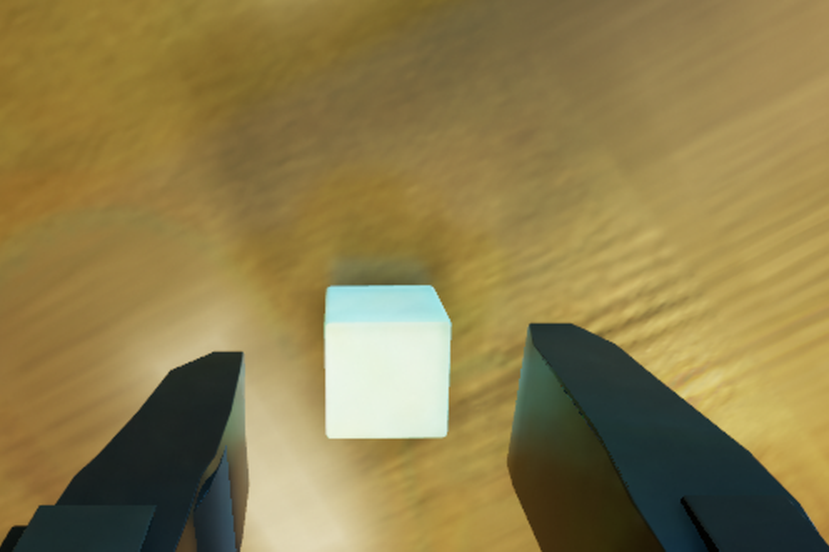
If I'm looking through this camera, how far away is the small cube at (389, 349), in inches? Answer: approximately 4.5 inches
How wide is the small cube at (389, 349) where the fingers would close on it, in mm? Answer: approximately 23 millimetres
